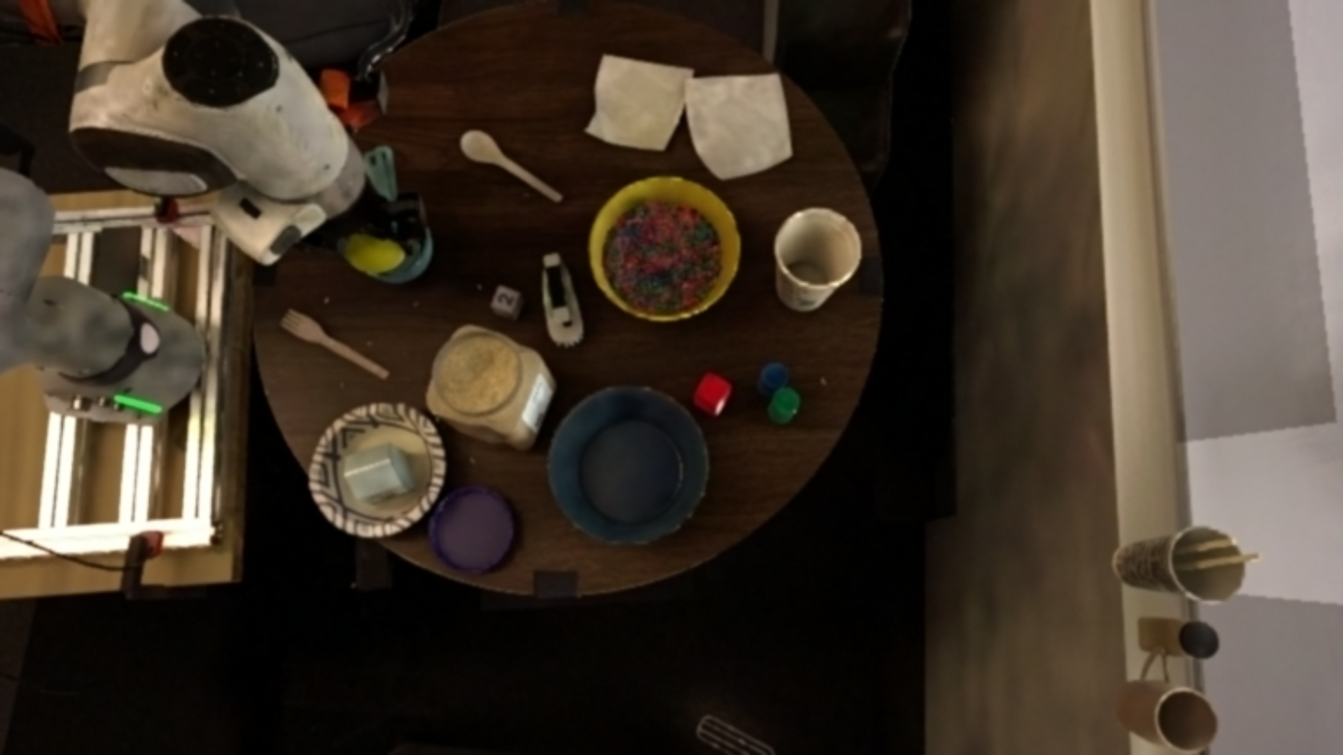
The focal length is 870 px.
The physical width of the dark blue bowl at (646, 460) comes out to 175 mm.
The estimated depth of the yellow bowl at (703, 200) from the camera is 1025 mm.
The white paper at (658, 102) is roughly 113 mm across.
